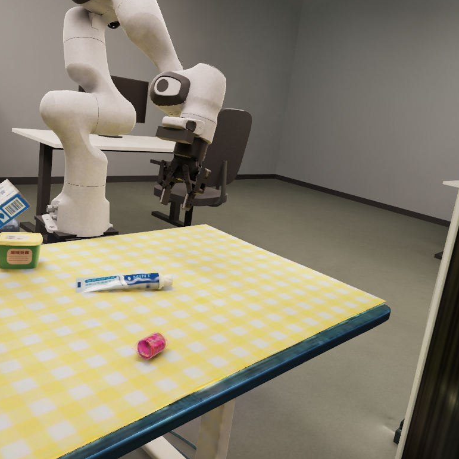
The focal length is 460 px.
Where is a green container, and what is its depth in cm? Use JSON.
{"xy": [15, 255], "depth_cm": 98.3}
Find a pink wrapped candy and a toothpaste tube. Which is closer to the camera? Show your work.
Pink wrapped candy: at (147, 347), depth ≈ 72.7 cm
Toothpaste tube: at (107, 283), depth ≈ 96.1 cm
Compare the depths: 72.7 < 96.1
Closer: pink wrapped candy
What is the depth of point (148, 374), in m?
0.699
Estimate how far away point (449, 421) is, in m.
1.195
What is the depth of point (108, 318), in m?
0.849
